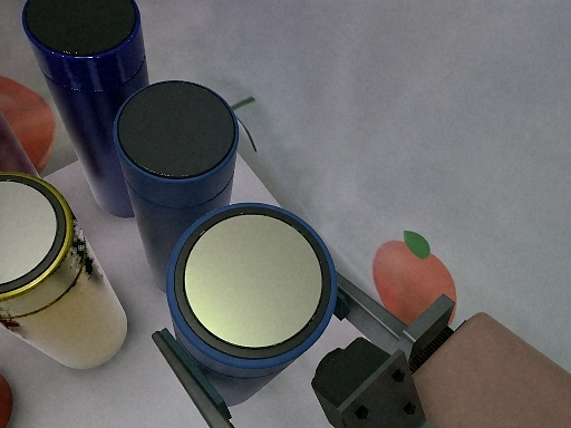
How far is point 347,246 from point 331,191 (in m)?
0.068

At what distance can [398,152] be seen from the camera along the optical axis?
0.350 m

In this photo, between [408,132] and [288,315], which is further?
[408,132]

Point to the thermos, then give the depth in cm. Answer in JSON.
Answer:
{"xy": [57, 327], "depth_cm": 27.3}

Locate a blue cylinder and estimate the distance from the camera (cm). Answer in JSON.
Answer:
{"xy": [180, 156], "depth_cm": 24.9}

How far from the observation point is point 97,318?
31.3 centimetres

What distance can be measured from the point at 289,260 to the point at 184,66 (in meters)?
0.394

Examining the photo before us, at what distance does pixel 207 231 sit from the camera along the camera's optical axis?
0.185 meters

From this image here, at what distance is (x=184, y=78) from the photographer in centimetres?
54.4

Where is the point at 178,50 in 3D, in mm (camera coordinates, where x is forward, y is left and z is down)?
(490, 106, -162)

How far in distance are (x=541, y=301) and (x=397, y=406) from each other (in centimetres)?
22.4

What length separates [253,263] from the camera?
0.183 metres

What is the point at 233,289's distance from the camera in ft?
0.583

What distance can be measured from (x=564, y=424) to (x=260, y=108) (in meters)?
0.441

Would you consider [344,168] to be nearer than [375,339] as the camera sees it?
No

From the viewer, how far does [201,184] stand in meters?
0.252

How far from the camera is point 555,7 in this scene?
0.217 m

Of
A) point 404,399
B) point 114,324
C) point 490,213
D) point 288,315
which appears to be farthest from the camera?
point 114,324

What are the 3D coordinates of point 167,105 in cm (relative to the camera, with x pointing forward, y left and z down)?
(26.1, 6.2, -5.7)
